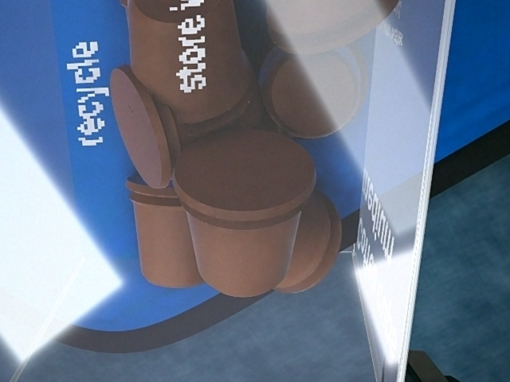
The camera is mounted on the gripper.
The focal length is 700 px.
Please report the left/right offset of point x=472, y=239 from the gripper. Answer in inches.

3.3 inches right or so.

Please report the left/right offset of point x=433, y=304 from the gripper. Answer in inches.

3.0 inches right or so.

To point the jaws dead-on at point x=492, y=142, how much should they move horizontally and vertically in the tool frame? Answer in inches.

Go 3.2 inches right and 1.7 inches up.

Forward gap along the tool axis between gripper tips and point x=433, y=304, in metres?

0.056 metres more.

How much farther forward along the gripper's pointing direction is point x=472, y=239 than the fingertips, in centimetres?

5.1 centimetres forward.

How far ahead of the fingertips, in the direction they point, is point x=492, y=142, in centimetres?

It's 4.1 centimetres.

